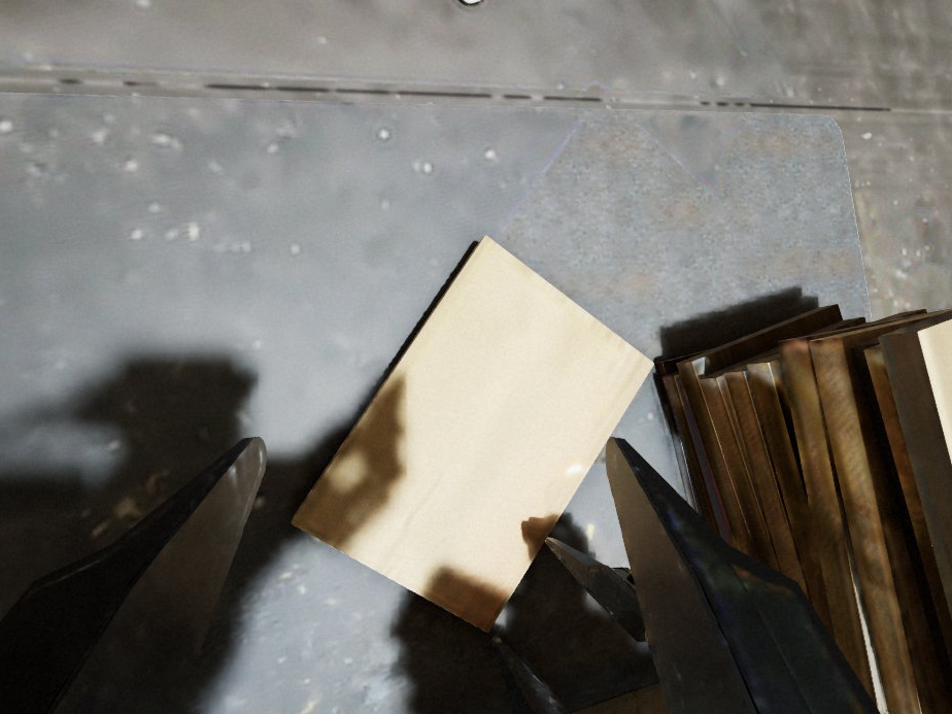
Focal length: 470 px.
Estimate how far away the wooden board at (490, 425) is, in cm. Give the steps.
Physical span ≈ 17.0 cm
Endpoints: (388, 577), (574, 302)
Span in the image = √((574 - 388)² + (577 - 302)²) = 332 px
Depth = focal length × physical span / span in the image = 470 × 17.0 / 332 = 24.1 cm
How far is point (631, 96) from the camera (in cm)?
32.2
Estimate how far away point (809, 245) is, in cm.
32.6
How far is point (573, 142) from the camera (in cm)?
28.3
